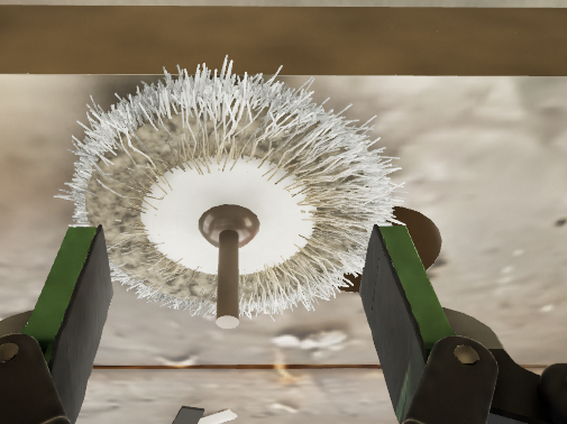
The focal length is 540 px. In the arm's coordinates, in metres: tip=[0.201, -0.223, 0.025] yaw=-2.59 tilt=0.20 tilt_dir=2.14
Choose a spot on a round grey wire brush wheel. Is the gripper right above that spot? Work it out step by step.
Round grey wire brush wheel: pixel (156, 189)
Spot straight below the gripper: (236, 225)
Offset right in the picture ≈ -0.023 m
Offset up in the picture ≈ 0.011 m
Picture right, in the arm's axes = (cos(yaw), sin(yaw)) = (cos(-2.59), sin(-2.59)) = (-0.852, -0.524)
Picture up, in the arm's axes = (-sin(yaw), cos(yaw)) = (0.524, -0.852)
Move = offset right * picture right + offset up * picture up = -0.023 * (-0.852, -0.524) + 0.011 * (0.524, -0.852) = (0.025, 0.003) m
Target = tip + move = (0.201, -0.223) + (0.025, 0.003) = (0.226, -0.220) m
Distance to move = sqrt(0.025^2 + 0.003^2) = 0.025 m
Lined up (within 0.02 m)? 0.025 >= 0.02, so no
